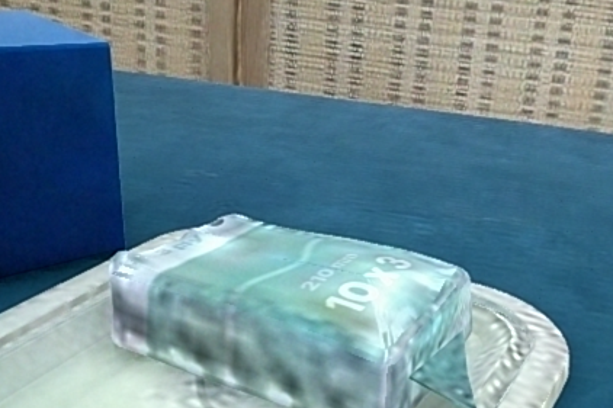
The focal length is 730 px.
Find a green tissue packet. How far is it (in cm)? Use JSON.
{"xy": [209, 305], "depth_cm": 15.6}
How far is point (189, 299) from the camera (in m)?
0.157
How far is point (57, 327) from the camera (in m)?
0.170
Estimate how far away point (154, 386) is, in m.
0.158
